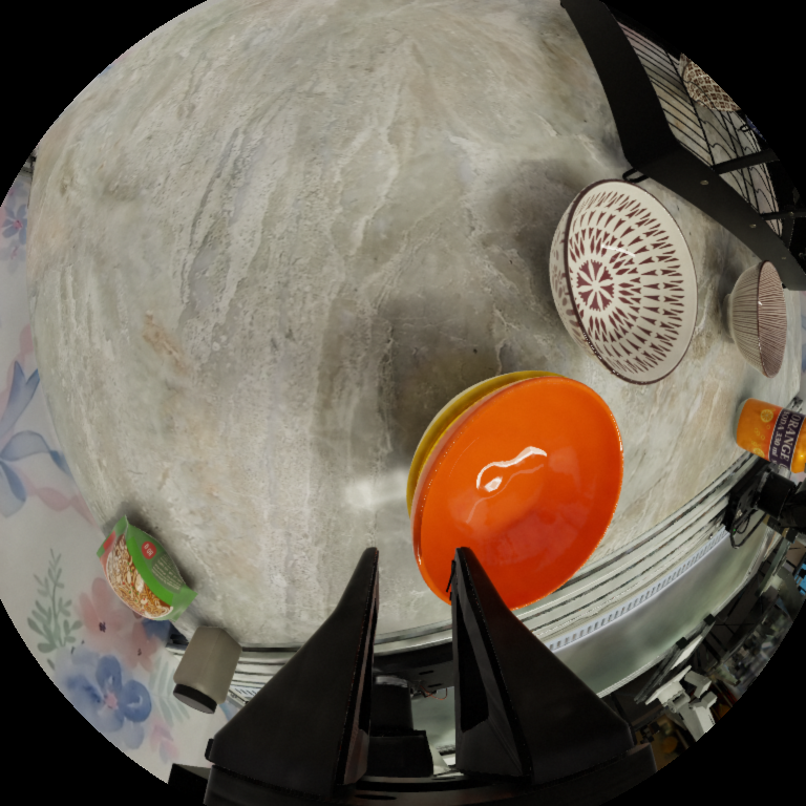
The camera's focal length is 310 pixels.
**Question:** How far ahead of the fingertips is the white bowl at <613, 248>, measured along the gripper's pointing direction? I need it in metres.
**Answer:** 0.120 metres ahead.

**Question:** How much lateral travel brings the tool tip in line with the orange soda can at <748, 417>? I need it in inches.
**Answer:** Approximately 15.2 inches to the right.

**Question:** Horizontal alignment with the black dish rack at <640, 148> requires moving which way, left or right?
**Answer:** The answer is right.

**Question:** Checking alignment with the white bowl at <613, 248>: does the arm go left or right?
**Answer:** Hmm, right.

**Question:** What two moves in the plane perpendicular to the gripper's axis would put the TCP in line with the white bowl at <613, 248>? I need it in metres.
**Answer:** Move 0.131 metres to the right and 0.116 metres up.

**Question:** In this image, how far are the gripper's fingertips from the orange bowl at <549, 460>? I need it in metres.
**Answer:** 0.105 metres from the fingertips.

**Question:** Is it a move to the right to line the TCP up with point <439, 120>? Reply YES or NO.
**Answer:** YES

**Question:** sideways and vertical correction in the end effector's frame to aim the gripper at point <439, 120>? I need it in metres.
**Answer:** The alignment correction needed for point <439, 120> in the gripper's frame is 0.017 metres to the right and 0.198 metres up.

